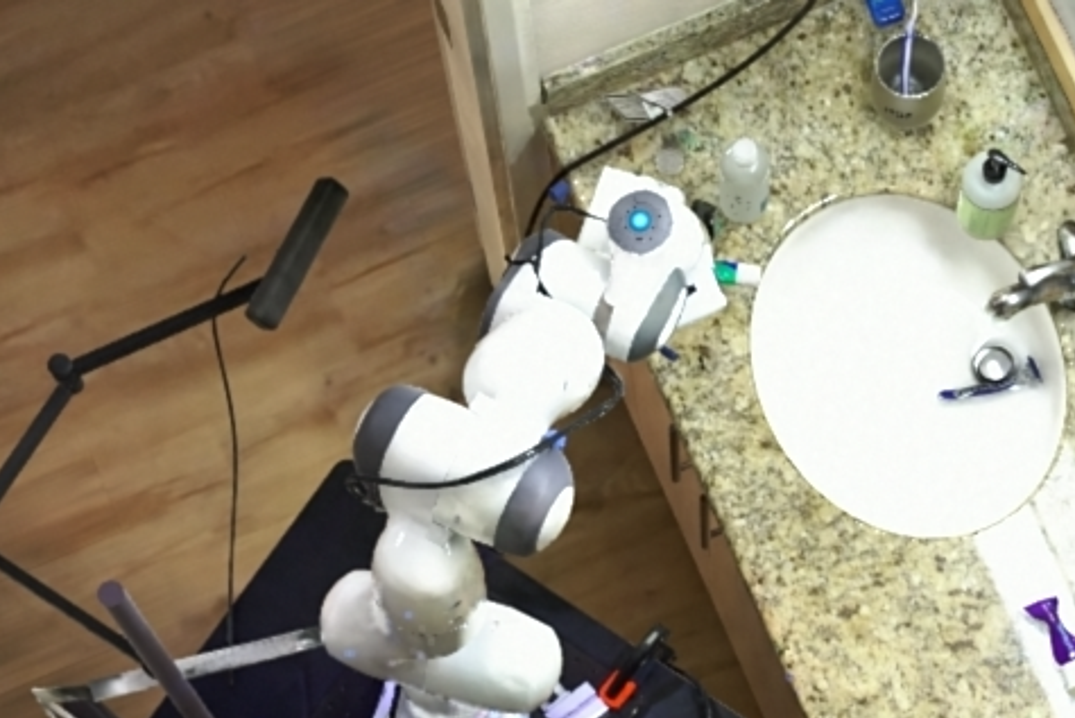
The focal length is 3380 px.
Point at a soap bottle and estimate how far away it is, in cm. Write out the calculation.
Position in the image: (981, 204)
Opposite edges: (959, 190), (1017, 205)
Size in pixels = √((1017 - 959)² + (205 - 190)²) = 60 px
True size ≈ 6.8 cm
Depth = focal length × true size / size in pixels = 3380 × 6.8 / 60 = 383.1 cm
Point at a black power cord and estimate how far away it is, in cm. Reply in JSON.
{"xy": [661, 116], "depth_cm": 383.9}
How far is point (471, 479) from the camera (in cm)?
315.3
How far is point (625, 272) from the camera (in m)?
3.475
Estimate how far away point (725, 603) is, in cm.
442.8
